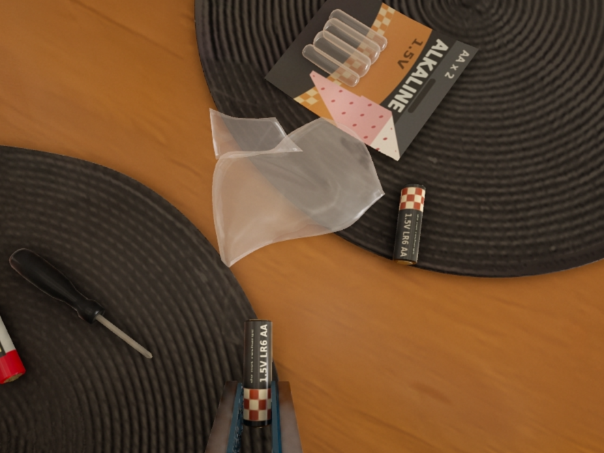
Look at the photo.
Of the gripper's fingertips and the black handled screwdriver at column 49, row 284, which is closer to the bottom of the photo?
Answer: The gripper's fingertips.
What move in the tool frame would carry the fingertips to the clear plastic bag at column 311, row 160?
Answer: Right by 33 millimeters / up by 125 millimeters / forward by 70 millimeters.
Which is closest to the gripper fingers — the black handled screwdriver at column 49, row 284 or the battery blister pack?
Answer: The black handled screwdriver.
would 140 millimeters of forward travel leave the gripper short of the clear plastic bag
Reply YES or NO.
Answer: NO.
